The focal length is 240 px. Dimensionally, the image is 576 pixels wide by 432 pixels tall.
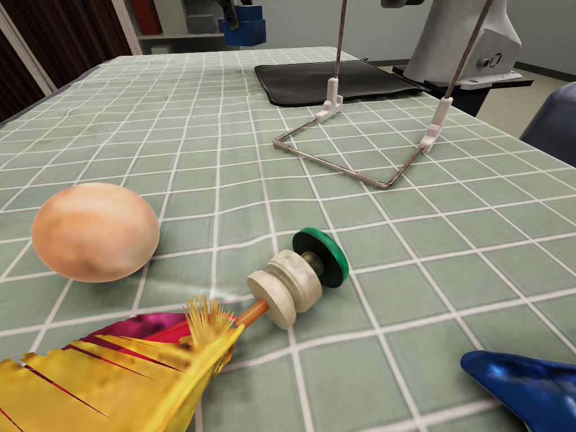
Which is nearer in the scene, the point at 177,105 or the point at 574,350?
the point at 574,350

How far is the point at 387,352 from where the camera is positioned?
12.4 cm

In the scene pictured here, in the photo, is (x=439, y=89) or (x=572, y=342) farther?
(x=439, y=89)

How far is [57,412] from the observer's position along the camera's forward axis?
2.94 inches

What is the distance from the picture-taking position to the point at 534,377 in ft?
0.30

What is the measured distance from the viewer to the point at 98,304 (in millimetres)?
146

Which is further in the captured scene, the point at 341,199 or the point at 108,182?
the point at 108,182

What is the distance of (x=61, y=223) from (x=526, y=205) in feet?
1.10

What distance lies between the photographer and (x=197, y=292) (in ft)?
0.49

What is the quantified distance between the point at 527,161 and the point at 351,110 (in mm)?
227

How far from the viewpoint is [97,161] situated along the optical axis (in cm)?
26.8

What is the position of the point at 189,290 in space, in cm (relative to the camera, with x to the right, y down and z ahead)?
(-6.3, 4.8, 15.2)

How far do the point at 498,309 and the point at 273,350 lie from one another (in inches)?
5.29

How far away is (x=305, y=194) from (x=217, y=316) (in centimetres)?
13.7

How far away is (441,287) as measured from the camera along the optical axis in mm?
151

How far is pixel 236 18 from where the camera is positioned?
1.448 ft

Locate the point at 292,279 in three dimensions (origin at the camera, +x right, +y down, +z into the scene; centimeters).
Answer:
(0.2, 3.2, 11.8)
